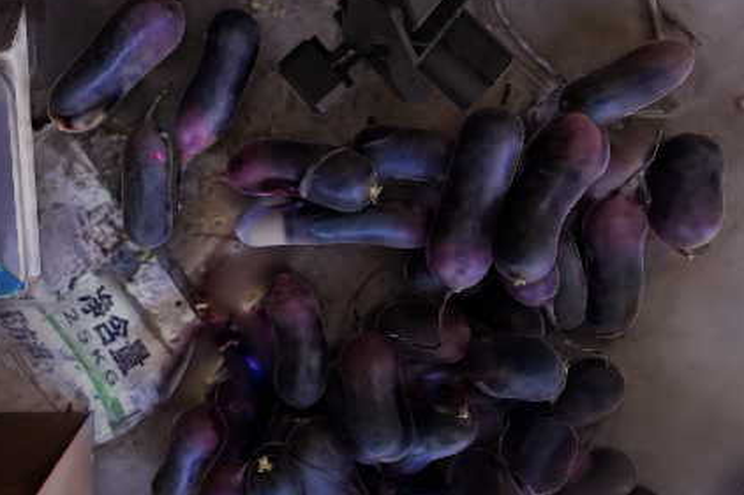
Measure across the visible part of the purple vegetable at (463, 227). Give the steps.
True size: about 6.2 cm
Opposite edges: (434, 217), (491, 237)
Apparent size = sqrt((491 - 434)^2 + (237 - 217)^2) = 60 px
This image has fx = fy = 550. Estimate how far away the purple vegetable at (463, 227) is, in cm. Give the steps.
Depth = focal length * true size / apparent size = 550 * 6.2 / 60 = 56.8 cm
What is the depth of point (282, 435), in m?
0.65
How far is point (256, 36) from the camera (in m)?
0.58
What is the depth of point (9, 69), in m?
0.54
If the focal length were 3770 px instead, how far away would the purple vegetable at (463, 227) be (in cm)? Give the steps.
Depth = focal length * true size / apparent size = 3770 * 6.2 / 60 = 389.6 cm
